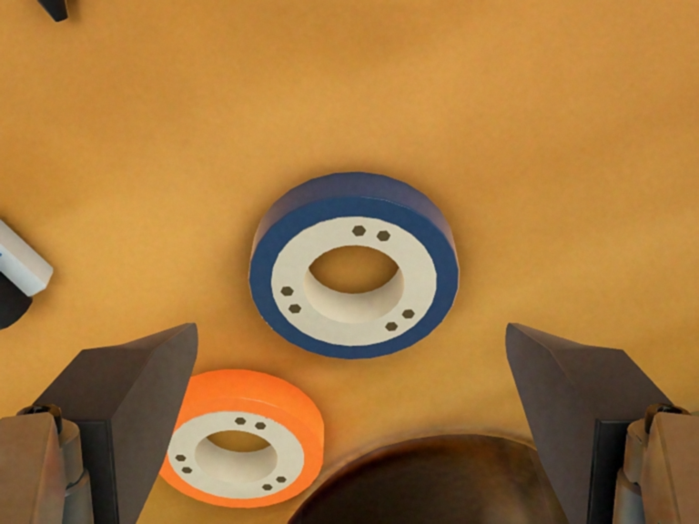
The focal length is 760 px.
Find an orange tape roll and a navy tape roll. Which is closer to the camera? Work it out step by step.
Orange tape roll: pixel (237, 403), depth: about 21.7 cm
Navy tape roll: pixel (423, 305), depth: about 19.4 cm
Compare the depths: 19.4 < 21.7
Closer to the camera: navy tape roll
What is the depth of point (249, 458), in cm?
24.6
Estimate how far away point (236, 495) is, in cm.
24.2
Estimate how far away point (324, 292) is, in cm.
20.3
